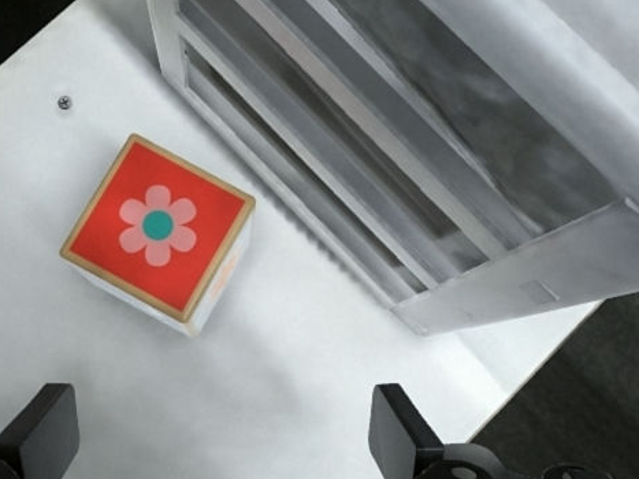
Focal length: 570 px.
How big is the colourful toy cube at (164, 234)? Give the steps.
Actual size ~ 7.0 cm
Edges: (93, 195), (233, 273)
Size in pixels = sqrt((233 - 93)**2 + (273 - 195)**2) = 160 px
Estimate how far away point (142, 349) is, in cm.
27.2
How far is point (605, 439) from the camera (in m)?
1.076
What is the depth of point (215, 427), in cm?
26.9
